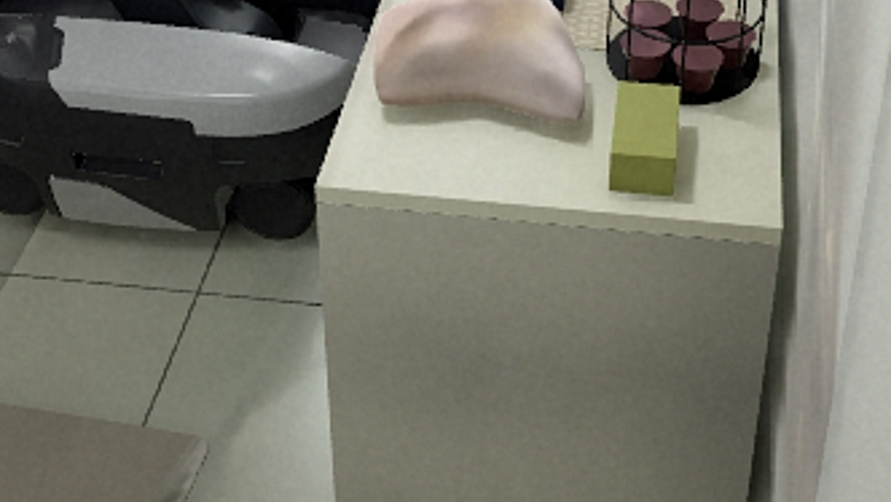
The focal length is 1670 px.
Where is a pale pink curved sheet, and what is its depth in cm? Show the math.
Pixel: (446, 63)
Edge pixels: (375, 38), (582, 62)
Apparent span = √((582 - 375)² + (62 - 38)²) = 208 px
True span ≈ 19.9 cm
Distance = focal length · true span / apparent span = 1670 · 19.9 / 208 = 159.8 cm
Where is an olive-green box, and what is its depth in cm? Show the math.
Pixel: (632, 157)
Edge pixels: (612, 136), (675, 141)
Apparent span = √((675 - 612)² + (141 - 136)²) = 63 px
True span ≈ 5.5 cm
Distance = focal length · true span / apparent span = 1670 · 5.5 / 63 = 145.8 cm
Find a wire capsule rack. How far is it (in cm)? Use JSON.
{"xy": [734, 81], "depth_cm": 157.5}
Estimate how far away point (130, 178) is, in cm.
268.8
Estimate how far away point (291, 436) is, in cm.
244.6
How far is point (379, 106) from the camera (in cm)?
155.6
